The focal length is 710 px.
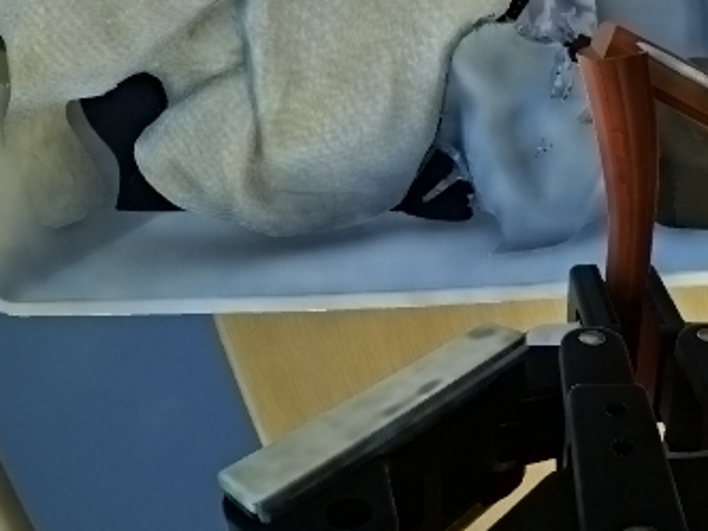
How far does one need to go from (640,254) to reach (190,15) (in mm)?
195

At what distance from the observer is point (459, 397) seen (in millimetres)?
106

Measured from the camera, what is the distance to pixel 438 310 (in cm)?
42.7

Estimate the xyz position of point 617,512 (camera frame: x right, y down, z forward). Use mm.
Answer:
(29, 28, 73)

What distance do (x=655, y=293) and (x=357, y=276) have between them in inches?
5.85

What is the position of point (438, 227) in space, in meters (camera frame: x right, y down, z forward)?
(0.040, -0.018, 0.340)

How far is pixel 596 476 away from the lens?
80mm

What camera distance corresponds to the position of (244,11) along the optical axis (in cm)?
25.4

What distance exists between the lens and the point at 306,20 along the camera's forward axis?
26.7 cm

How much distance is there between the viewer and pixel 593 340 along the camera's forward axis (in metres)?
0.119

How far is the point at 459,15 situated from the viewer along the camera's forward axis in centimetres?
30.5

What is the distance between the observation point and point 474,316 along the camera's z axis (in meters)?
0.425

